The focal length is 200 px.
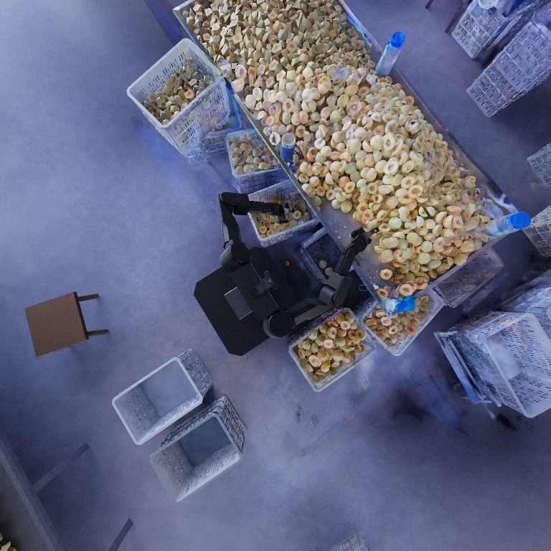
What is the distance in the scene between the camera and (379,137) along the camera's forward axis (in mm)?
1090

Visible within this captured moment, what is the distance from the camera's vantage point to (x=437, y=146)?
124.0 cm

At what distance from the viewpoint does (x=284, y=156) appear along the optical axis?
127.1 cm

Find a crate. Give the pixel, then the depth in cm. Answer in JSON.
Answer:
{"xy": [219, 418], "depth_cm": 133.8}

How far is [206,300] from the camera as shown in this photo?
142.2 centimetres

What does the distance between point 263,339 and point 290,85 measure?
62.49 inches

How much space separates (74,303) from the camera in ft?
4.721

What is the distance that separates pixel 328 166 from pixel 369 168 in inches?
9.35

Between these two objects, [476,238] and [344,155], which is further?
[476,238]

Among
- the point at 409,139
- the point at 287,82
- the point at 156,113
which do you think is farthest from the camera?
the point at 156,113

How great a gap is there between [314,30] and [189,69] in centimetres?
83.7

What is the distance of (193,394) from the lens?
159.7 cm

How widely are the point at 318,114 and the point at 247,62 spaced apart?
0.555 metres

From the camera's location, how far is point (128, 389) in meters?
1.348

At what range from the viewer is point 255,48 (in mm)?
1259

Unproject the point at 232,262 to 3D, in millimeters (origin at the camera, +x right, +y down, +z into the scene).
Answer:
(-205, -60, 969)

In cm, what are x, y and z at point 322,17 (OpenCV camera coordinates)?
(30.3, -166.2, 130.3)

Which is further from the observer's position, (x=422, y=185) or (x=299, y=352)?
(x=299, y=352)
